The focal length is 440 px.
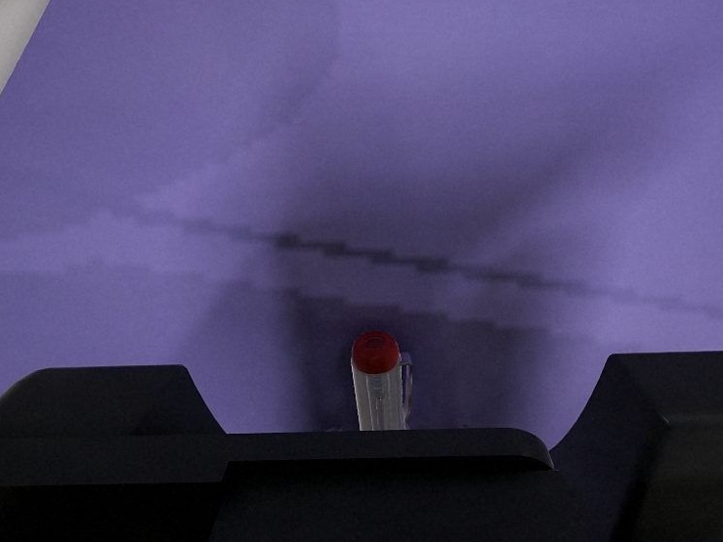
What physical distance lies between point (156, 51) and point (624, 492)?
118 mm

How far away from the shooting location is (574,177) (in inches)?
4.40

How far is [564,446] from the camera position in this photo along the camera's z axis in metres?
0.064

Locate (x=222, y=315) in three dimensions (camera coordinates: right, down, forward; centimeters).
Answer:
(-4.3, 1.4, 14.0)

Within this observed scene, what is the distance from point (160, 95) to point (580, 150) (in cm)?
10.4

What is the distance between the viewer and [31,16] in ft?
0.344

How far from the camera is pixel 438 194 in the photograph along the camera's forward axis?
0.382 ft

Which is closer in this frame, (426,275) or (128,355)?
(426,275)

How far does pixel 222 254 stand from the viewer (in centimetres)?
12.9

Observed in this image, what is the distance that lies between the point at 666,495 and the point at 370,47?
97mm

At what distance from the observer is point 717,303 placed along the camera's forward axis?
12.7 cm

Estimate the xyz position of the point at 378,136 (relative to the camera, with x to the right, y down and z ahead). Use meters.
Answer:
(0.005, -0.034, 0.110)

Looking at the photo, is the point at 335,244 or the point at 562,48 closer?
the point at 562,48

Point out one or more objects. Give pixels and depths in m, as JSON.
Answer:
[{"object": "clear screwdriver", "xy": [379, 405], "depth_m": 0.134}]

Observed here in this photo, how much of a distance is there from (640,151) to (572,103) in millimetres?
23

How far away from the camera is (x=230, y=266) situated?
13.1 cm

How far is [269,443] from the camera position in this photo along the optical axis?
0.040 m

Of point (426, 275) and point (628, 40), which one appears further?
point (426, 275)
